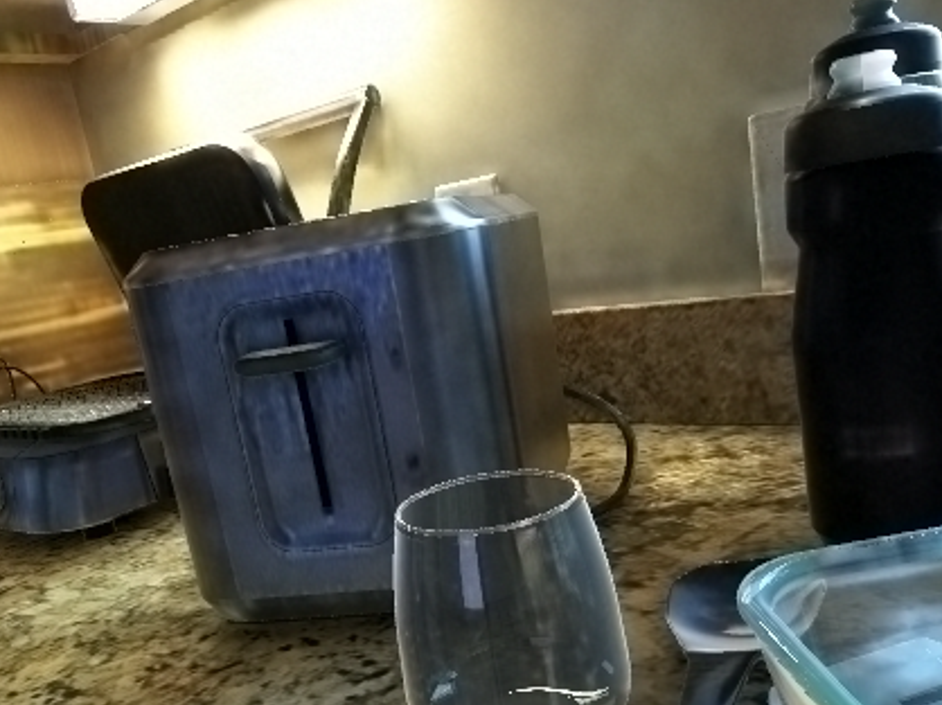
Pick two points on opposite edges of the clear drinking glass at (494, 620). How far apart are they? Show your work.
Actual size ≈ 7.8 cm
Endpoints: (396, 637), (617, 601)
Apparent size = √((617 − 396)² + (637 − 601)²) = 224 px
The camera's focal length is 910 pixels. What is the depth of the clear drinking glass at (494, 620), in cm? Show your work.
Depth = focal length × actual size ÷ apparent size = 910 × 7.8 ÷ 224 = 31.7 cm
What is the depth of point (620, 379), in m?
0.75
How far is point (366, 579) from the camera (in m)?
0.43
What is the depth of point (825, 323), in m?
0.40
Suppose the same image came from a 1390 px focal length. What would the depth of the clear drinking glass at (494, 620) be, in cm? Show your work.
Depth = focal length × actual size ÷ apparent size = 1390 × 7.8 ÷ 224 = 48.4 cm
